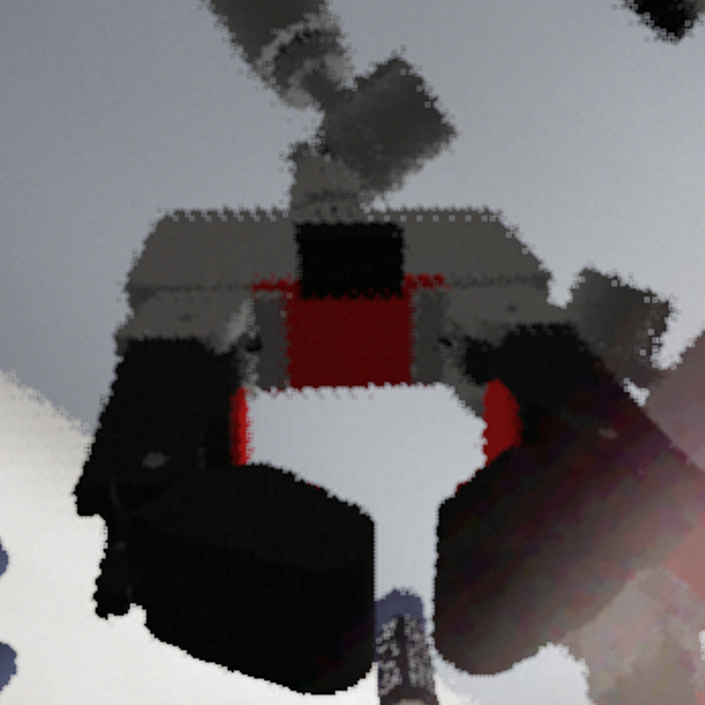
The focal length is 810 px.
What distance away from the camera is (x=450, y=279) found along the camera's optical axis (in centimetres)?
13.9

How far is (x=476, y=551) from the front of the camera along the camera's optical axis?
5.80 inches

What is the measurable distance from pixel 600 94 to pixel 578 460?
0.210 ft

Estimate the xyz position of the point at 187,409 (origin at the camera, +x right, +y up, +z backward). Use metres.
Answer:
(-0.028, -0.010, -0.143)

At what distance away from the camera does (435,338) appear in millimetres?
141

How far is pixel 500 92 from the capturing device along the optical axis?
0.133m

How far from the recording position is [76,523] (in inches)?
5.80

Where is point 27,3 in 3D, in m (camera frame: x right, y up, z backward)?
(-0.050, 0.054, -0.132)

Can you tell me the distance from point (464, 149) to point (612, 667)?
0.331ft

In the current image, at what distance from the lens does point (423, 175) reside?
13.6 cm

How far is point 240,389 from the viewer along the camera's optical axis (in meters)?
0.143

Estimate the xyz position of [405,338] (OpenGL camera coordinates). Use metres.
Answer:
(0.009, 0.002, -0.141)

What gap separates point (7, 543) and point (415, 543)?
7.1 cm

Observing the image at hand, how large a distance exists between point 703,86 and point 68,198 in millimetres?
108

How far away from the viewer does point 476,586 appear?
149 mm

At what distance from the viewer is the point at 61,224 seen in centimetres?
13.8

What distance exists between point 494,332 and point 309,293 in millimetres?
33
